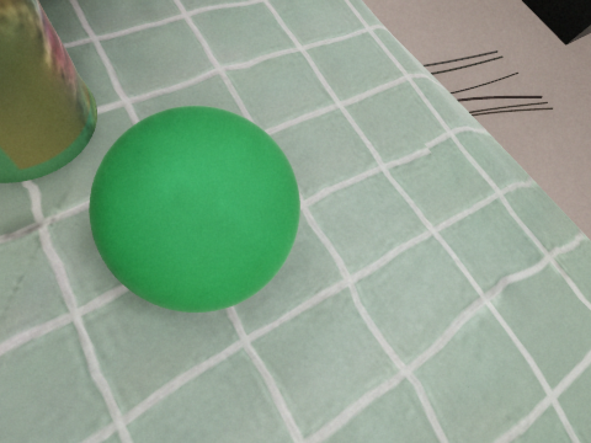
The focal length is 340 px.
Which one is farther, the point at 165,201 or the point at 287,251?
the point at 287,251

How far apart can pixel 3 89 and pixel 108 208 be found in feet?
0.17

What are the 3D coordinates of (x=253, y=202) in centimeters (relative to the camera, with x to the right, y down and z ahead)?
(-1.1, -0.5, 8.2)

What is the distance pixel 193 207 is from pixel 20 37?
0.235ft

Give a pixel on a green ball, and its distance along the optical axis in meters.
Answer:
(212, 211), 0.077 meters

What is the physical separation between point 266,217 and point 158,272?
1.17 inches

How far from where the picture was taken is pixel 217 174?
0.08 meters

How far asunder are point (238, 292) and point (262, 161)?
0.04 metres

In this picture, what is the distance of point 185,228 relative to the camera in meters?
0.08

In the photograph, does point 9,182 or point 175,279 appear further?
point 9,182

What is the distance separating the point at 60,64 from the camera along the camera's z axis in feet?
0.35

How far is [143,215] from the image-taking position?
7.5cm

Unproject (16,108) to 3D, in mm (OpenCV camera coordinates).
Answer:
(-86, -35, 96)

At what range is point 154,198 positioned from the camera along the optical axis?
0.246ft

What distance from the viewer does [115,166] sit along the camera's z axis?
79 millimetres

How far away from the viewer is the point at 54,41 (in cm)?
10.3

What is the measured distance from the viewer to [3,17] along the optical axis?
3.19 inches
